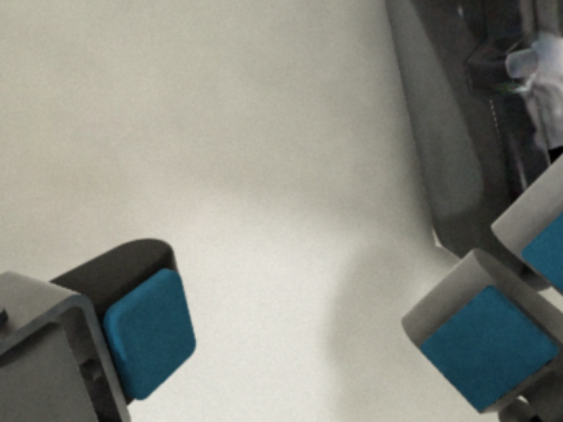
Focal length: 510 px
measured distance the spot at (x=181, y=91) to the spot at (x=414, y=359) (inches) ... 5.6
measured distance the spot at (x=391, y=232) to the spot at (x=504, y=392) (inches) ... 4.2
measured distance the spot at (x=413, y=230) to the spot at (x=17, y=51) (inches) ... 6.4
camera distance difference the spot at (x=414, y=359) vs the spot at (x=17, y=51) (inches) ... 1.3
depth of the spot at (x=8, y=182) (inches) ... 7.2
the spot at (x=504, y=392) or the spot at (x=181, y=91) nearer camera ... spot at (x=504, y=392)
